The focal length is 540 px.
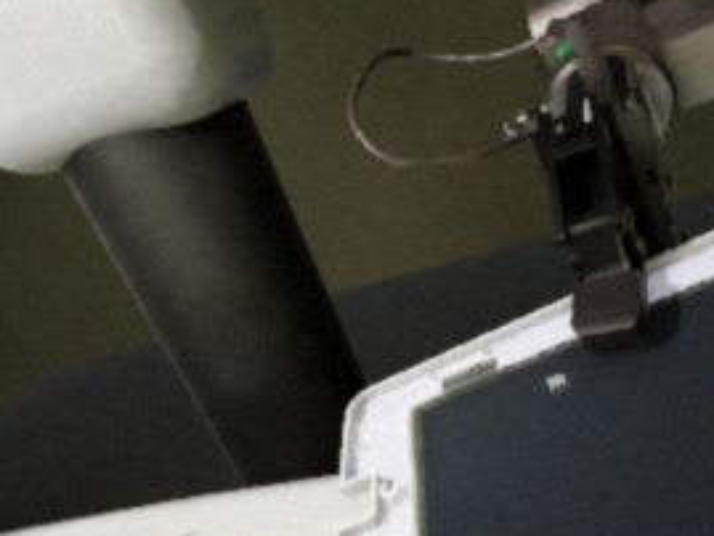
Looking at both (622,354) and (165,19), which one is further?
(165,19)

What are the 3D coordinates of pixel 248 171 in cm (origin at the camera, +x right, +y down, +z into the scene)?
(-7.0, -6.4, 36.6)

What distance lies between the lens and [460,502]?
5.09 inches

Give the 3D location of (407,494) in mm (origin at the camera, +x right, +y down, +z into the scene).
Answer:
(14, 60, 142)

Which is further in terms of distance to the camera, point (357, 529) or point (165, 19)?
point (165, 19)

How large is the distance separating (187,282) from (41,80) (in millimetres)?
136

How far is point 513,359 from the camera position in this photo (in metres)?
0.156

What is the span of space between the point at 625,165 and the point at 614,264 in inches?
1.32

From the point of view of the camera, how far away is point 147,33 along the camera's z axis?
28.8cm

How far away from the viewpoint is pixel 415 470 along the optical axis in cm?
14.6

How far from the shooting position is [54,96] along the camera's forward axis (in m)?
0.308

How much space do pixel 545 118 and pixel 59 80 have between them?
0.863 feet

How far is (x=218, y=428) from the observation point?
41.7 cm

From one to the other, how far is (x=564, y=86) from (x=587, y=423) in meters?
0.168

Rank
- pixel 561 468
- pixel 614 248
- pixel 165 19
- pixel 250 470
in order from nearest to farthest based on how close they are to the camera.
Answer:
pixel 561 468 → pixel 614 248 → pixel 165 19 → pixel 250 470

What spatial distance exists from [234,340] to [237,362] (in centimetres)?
1.6

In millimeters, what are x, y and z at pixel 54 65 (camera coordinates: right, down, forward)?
(-158, -107, 300)

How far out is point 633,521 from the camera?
102mm

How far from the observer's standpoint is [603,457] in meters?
0.116

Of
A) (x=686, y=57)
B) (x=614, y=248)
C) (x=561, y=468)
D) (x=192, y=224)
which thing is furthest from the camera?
(x=192, y=224)

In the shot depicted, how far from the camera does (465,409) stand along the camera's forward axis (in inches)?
5.95

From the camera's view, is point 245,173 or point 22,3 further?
point 245,173

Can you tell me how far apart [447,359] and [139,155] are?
245 millimetres
